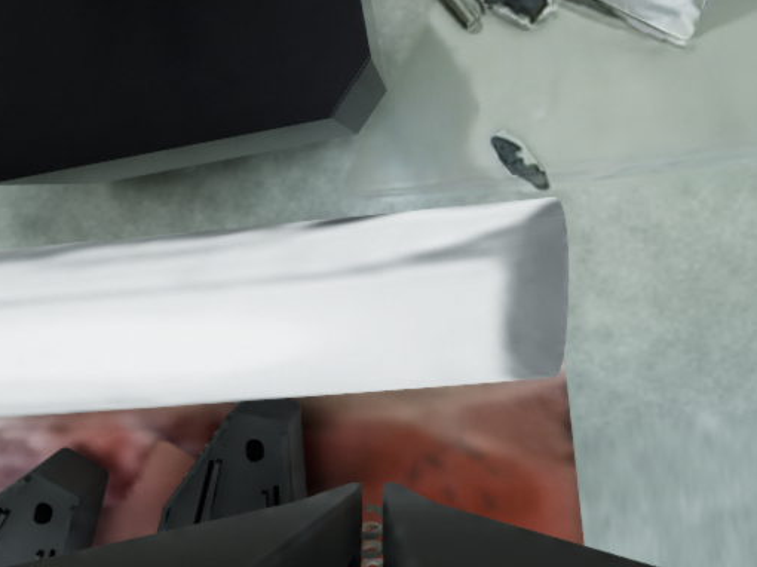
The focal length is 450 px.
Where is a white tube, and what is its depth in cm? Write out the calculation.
Location: (5, 356)
Opposite edges: (188, 231), (202, 403)
Size in pixels = sqrt((202 - 188)^2 + (403 - 231)^2) = 173 px
True size ≈ 3.8 cm
Depth = focal length * true size / size in pixels = 450 * 3.8 / 173 = 9.9 cm
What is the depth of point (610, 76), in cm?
76.9
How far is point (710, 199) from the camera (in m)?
0.775
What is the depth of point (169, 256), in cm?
10.0
